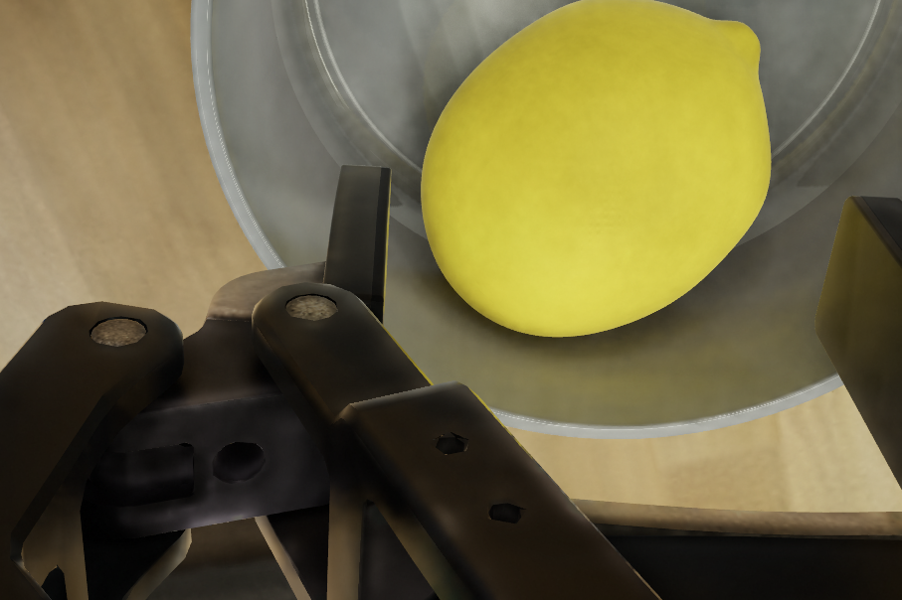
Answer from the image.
[request] Does the toy lemon located at column 516, row 187 appear on the left or right relative to the tool tip? Reply in plain English.
[reply] Left, that's it.
[request] Looking down the gripper's axis, how far ahead of the tips is the spot at pixel column 815, row 186? I need it in m. Roughly is fine. Reply in plain English.
[reply] I'd say 0.05 metres.
[request] how far left right up down to get on the spot at pixel column 253, row 129
I need it in m. Roughly is fine. Reply in plain English.
[reply] Go 0.05 metres left and 0.01 metres up.
[request] aligned with the spot at pixel column 815, row 186 within 0.02 metres? (yes/no)
[reply] No.
[request] How deep is the spot at pixel column 253, row 129 relative to the fingertips, in the gripper's pointing direction? I need it in m. Roughly is fine. Reply in plain English.
[reply] Estimated 0.02 metres.
